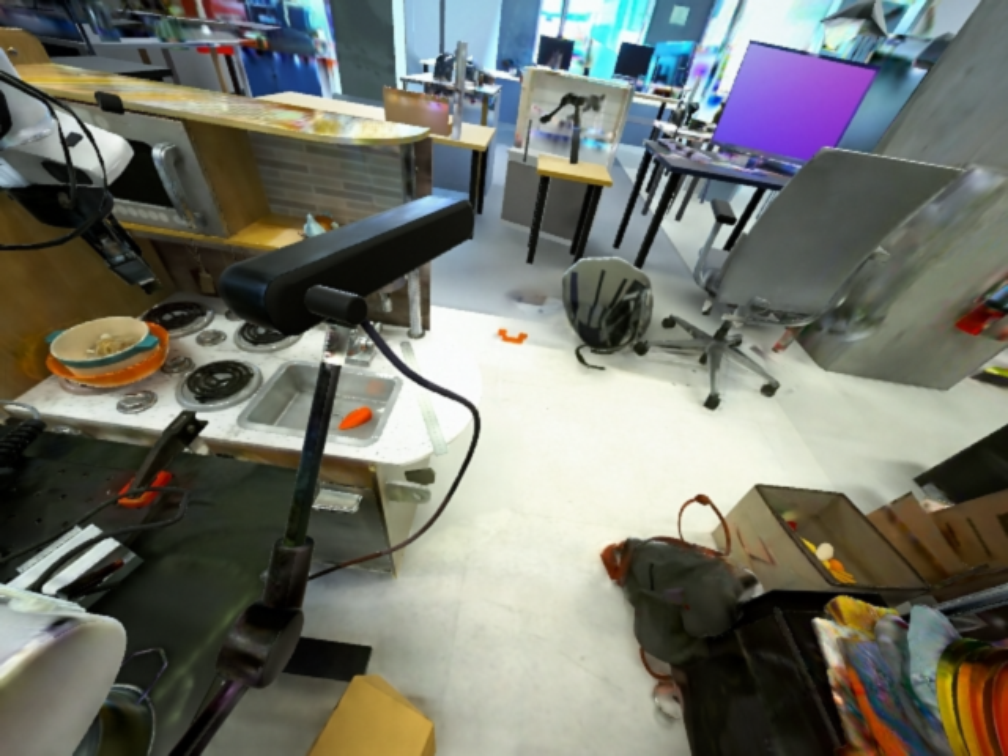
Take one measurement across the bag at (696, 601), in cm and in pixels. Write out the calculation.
Actual size ≈ 28.8 cm
Endpoints: (634, 633), (754, 573)
Size in pixels = sqrt((754 - 634)^2 + (633 - 573)^2) = 134 px
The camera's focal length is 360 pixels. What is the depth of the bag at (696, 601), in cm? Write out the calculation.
Distance = focal length * actual size / size in pixels = 360 * 28.8 / 134 = 77.4 cm
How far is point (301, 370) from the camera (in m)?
0.757
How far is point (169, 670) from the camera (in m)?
0.293
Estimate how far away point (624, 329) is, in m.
1.892
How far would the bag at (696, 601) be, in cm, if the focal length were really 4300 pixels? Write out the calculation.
Distance = focal length * actual size / size in pixels = 4300 * 28.8 / 134 = 924.2 cm
